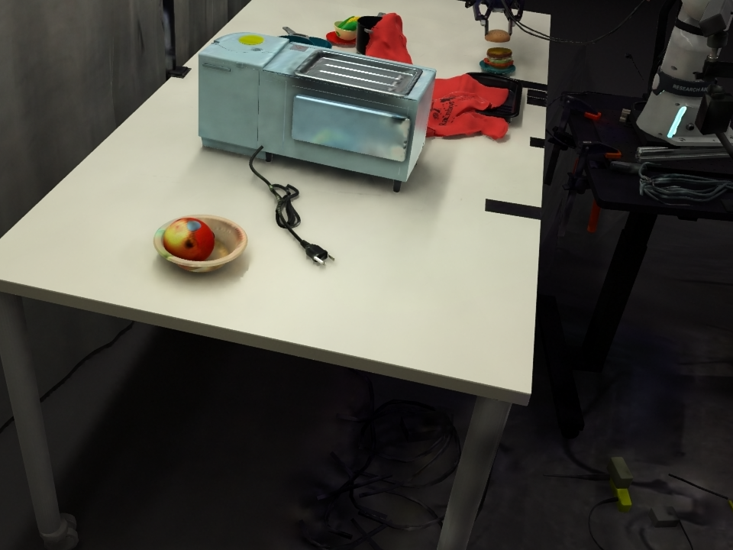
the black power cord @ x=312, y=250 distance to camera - 1.42 m
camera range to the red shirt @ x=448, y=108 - 1.93 m
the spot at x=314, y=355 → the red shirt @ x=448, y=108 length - 0.89 m
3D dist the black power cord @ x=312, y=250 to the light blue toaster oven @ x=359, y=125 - 0.29 m
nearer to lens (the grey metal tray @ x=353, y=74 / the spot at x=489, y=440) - The spot at x=489, y=440
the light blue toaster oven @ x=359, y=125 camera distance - 1.57 m
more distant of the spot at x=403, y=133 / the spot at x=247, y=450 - The spot at x=247, y=450
